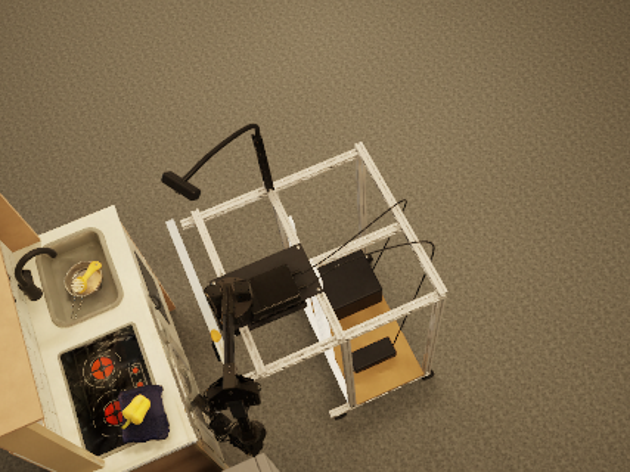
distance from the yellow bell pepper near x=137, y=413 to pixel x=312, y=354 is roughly 40 cm
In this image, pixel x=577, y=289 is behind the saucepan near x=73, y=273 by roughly 54 cm.
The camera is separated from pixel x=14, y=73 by 304 cm.
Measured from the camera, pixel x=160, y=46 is 305 cm away.
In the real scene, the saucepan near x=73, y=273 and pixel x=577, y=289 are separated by 157 cm, point to point.
